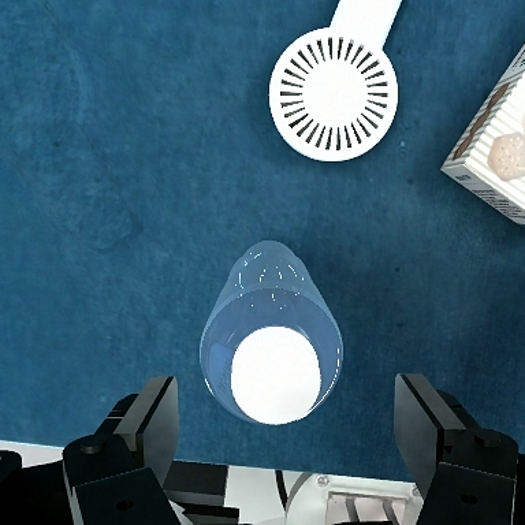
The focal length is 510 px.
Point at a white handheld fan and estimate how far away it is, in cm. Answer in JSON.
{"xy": [332, 73], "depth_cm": 35.4}
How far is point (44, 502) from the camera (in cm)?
9.5
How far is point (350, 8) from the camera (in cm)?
35.5
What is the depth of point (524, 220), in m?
0.383
